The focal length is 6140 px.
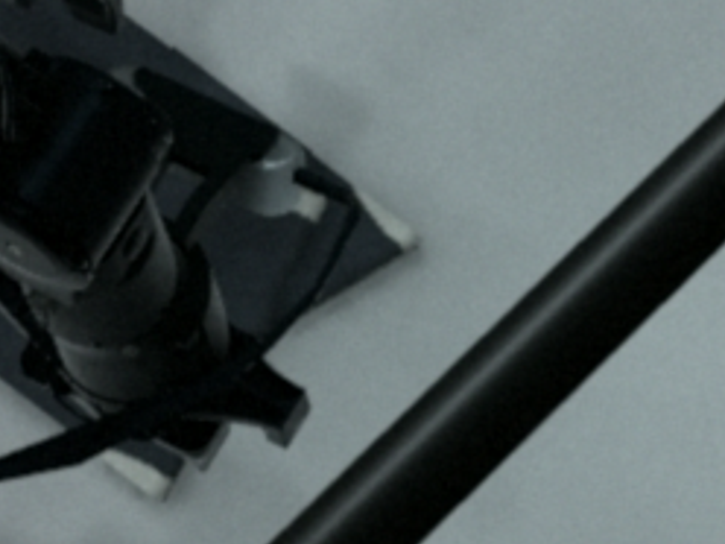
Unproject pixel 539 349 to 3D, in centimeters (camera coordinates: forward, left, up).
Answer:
(136.9, -3.9, -1.7)

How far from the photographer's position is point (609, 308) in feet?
4.52

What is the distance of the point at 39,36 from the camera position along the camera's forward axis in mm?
2646

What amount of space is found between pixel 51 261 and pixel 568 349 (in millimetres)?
862

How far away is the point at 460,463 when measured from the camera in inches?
53.42

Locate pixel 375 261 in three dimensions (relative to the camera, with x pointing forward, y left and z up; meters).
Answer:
(2.600, -0.006, 0.004)

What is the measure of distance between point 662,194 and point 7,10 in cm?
128.4

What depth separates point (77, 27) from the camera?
264.9 centimetres

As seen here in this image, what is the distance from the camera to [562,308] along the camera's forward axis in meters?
1.37

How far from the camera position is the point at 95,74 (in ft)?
7.30

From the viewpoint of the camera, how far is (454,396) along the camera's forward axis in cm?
136.2

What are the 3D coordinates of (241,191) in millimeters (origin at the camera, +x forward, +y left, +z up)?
(2367, 47, 31)

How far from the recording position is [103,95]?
2221 millimetres

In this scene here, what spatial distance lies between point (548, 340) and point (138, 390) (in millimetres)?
987

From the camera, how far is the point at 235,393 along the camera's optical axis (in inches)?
92.68
